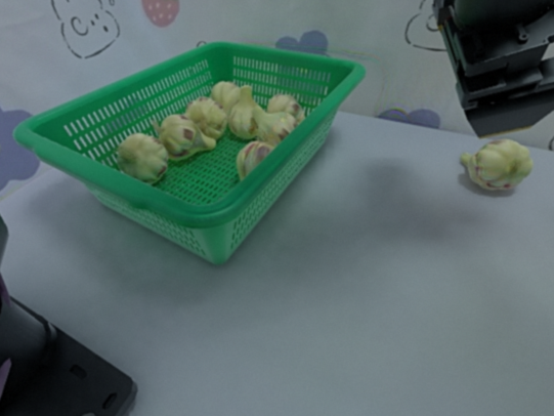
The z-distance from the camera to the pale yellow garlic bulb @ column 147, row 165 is 343 millimetres.
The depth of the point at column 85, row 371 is 204 millimetres.
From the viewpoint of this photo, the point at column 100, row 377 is 198 millimetres away.
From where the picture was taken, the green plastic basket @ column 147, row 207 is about 203 millimetres away.
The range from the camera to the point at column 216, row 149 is 433 millimetres.
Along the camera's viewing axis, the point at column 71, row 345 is 212 millimetres out.
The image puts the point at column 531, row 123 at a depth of 232 millimetres.
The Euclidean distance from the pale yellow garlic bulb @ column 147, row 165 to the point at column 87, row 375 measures 226 millimetres.
